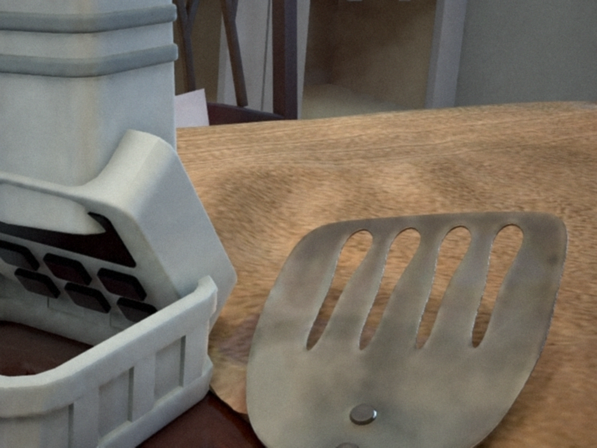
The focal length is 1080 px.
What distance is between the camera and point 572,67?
6.478 ft

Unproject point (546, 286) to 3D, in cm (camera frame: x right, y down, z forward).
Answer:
(5.8, 1.5, 25.5)

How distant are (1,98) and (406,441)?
11.3 cm

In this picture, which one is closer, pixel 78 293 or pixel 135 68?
pixel 135 68

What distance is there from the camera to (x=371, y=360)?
246 millimetres

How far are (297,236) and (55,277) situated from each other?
0.342 ft

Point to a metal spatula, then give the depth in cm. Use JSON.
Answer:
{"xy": [306, 407], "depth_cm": 23.7}

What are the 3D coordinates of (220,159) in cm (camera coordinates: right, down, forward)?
(-3.2, -2.6, 44.3)

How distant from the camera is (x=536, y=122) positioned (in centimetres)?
56.3

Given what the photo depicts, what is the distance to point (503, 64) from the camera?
82.79 inches

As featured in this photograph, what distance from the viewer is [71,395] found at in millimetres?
207

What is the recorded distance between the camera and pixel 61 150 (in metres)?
0.23

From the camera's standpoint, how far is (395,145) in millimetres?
494

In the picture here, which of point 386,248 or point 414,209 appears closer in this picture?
point 386,248

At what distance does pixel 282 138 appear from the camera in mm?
487

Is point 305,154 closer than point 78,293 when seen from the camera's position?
No

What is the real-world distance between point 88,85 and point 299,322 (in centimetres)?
7.7

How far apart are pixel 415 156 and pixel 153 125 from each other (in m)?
0.24
